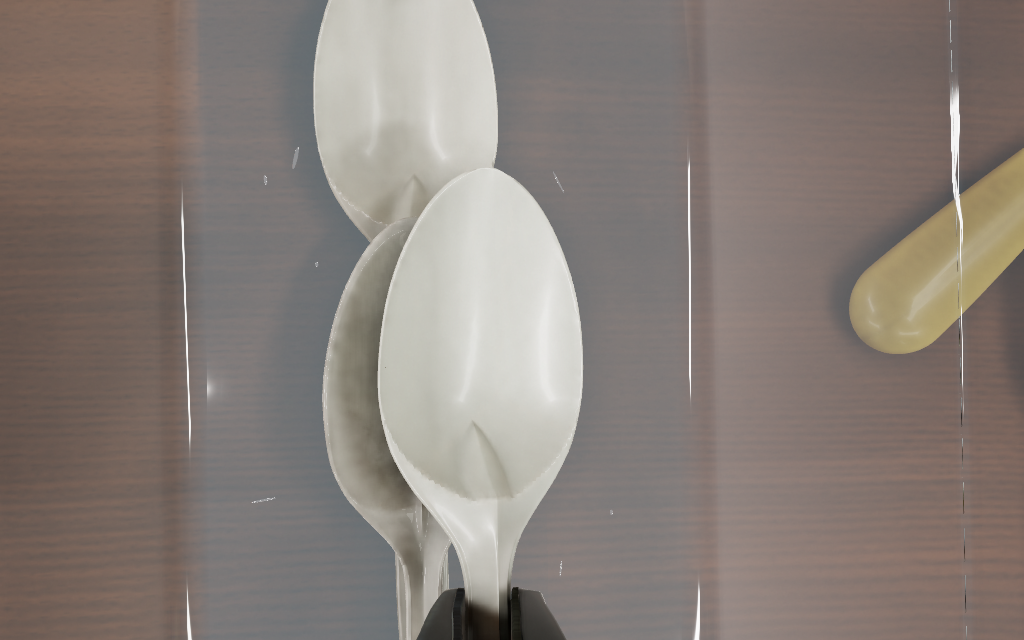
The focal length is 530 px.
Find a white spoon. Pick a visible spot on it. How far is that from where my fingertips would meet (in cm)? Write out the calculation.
Where the fingertips would meet: pixel (491, 631), depth ≈ 8.7 cm
White spoon: pixel (491, 342), depth ≈ 10.0 cm
Forward = object depth - fingertip depth = 10.0 - 8.7 = 1.3 cm
Right of the fingertips ≈ -0.1 cm
Down from the fingertips ≈ -4.7 cm
Distance = √(forward² + right² + down²) = √(1.3² + (-0.1)² + (-4.7)²) = 4.9 cm
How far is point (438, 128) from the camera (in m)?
0.12
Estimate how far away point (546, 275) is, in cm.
9.8
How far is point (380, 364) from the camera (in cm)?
8.4
